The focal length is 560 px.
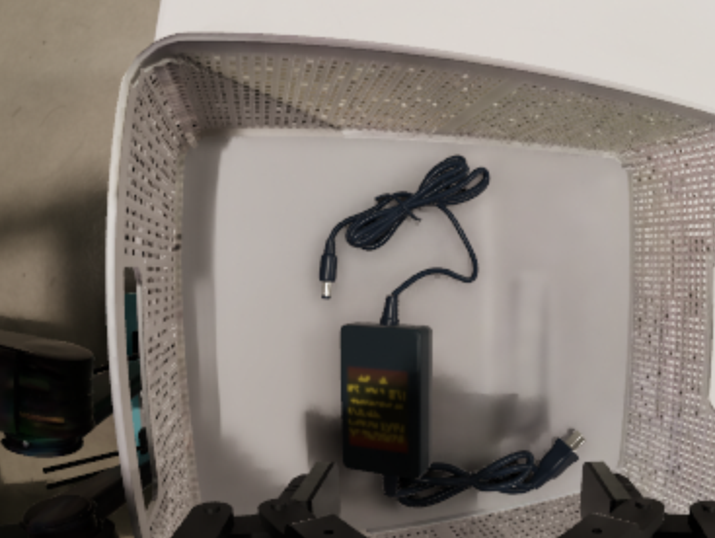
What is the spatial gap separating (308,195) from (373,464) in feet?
0.543

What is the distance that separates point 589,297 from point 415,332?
0.164 metres

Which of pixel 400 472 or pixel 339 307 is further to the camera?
pixel 339 307

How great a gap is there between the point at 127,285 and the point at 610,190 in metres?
0.899

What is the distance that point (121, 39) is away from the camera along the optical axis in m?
1.010

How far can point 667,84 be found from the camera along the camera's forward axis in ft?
1.359

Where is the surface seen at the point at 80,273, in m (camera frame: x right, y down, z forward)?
(-0.538, 0.003, 1.001)

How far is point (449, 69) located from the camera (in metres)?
0.241

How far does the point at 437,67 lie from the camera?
9.34 inches

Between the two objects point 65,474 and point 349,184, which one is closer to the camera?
point 349,184

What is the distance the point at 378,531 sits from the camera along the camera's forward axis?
35.1 cm

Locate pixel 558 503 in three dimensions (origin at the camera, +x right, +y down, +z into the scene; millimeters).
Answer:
(148, 178, 377)

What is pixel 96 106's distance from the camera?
1003mm

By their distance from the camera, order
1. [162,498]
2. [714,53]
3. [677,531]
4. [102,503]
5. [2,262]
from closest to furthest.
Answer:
1. [677,531]
2. [162,498]
3. [714,53]
4. [102,503]
5. [2,262]

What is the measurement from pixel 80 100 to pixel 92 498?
29.90 inches

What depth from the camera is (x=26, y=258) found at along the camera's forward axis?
38.32 inches

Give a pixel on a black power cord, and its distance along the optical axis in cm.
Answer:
(376, 410), 31.6 cm

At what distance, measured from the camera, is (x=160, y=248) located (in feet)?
0.937
